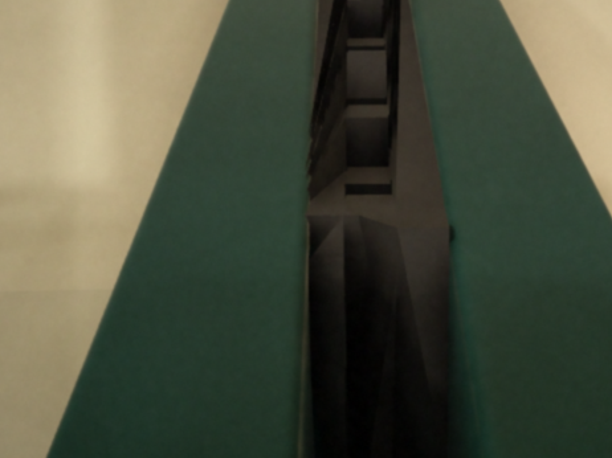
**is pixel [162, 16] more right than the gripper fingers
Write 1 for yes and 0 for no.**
0

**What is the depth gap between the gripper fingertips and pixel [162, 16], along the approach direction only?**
0.9 centimeters

